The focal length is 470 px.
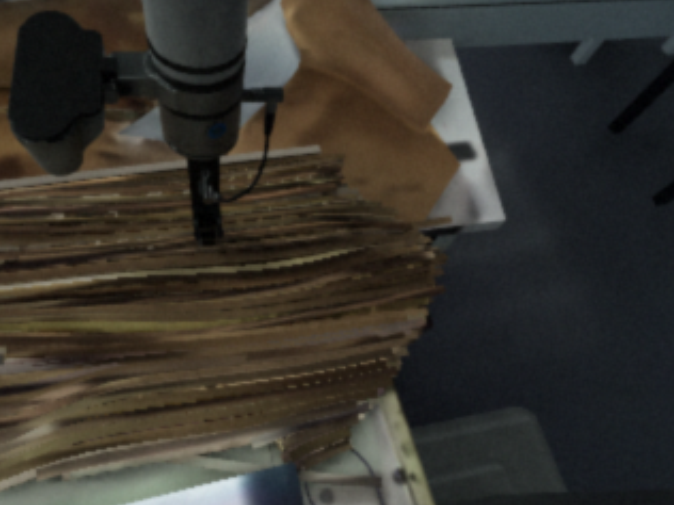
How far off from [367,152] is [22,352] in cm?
50.8

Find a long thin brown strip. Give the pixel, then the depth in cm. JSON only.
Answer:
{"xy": [175, 239], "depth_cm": 46.4}

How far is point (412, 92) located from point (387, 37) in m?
0.087

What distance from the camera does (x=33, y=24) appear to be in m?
0.263

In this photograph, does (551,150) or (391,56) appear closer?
(391,56)

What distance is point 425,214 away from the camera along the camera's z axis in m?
0.696

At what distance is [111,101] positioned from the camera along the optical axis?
27.1cm

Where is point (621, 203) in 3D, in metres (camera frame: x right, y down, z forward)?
(1.044, -0.187, 1.968)

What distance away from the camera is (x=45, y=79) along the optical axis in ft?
0.812

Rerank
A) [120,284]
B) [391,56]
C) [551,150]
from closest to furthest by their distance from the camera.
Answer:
[120,284] → [391,56] → [551,150]

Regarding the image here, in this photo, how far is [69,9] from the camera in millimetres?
591

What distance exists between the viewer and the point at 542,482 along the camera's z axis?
1104mm

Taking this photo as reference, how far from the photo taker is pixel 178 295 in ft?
1.448

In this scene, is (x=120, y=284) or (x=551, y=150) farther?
(x=551, y=150)

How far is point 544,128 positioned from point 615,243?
1.812ft

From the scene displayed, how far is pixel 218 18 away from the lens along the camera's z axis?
0.775 feet

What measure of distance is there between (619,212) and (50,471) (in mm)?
2059

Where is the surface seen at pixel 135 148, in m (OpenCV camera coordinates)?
(-0.288, -0.144, 0.622)
